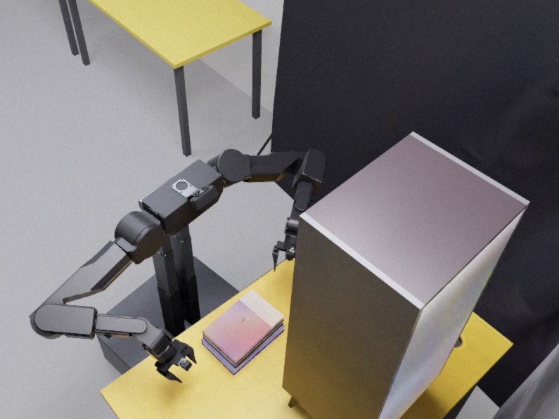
Q1. farther from camera: the spot at pixel (144,354) than the spot at pixel (45,331)? True or false?
A1. true

Q2. Quick one: depth of the spot at pixel (511,200)?
A2. around 133 cm

Q3. Give me the depth of the blue violet book located at (209,348).
A3. around 207 cm

Q4. Compute the depth of the cabinet located at (349,365) in camera coordinates.
A4. around 147 cm

Q5. From where this photo was taken, how far away is the spot at pixel (339,332)?
A5. around 141 cm

Q6. Range to the spot at pixel (304,289)?
A6. around 143 cm

Q7. Is the spot at pixel (207,299) less than 500 cm out from the lens? True or false?
A7. true

Q8. i need the depth for the spot at pixel (372,310)
A8. around 126 cm

